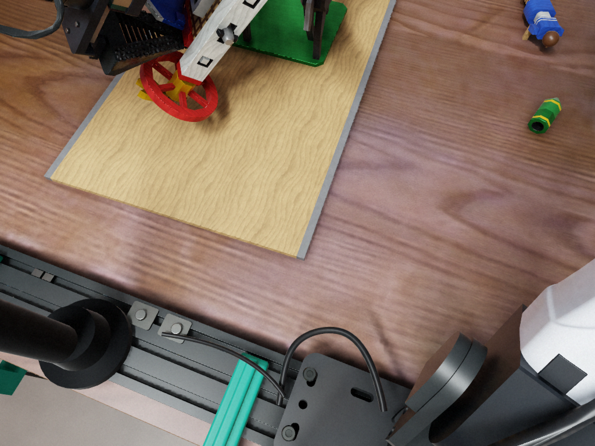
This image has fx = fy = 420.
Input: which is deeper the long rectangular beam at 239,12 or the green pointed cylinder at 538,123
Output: The green pointed cylinder.
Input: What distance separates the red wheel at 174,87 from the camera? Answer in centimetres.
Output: 37.2 centimeters.
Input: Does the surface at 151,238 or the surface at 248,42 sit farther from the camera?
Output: The surface at 248,42.
